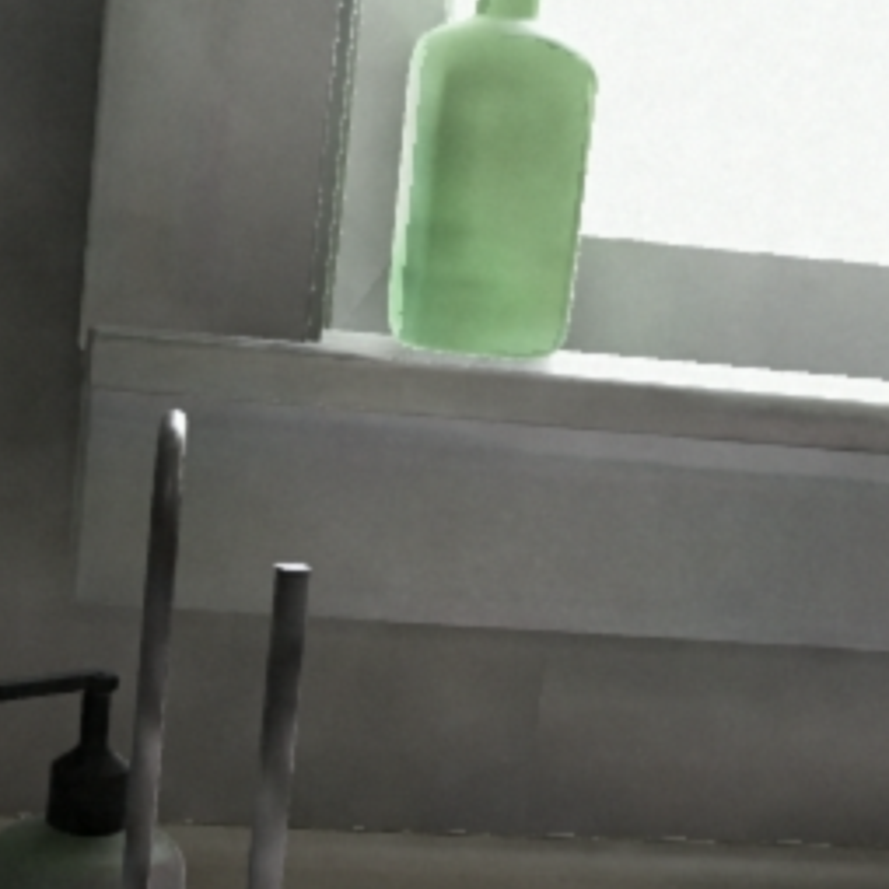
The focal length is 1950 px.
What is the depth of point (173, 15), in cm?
71.3
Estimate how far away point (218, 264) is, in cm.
73.5
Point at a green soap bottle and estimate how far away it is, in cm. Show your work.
Location: (488, 138)
Edge pixels: (402, 156), (587, 176)
Span in the image = √((587 - 402)² + (176 - 156)²) = 186 px
True span ≈ 7.1 cm
Depth = focal length × true span / span in the image = 1950 × 7.1 / 186 = 74.4 cm
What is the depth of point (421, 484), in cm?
76.1
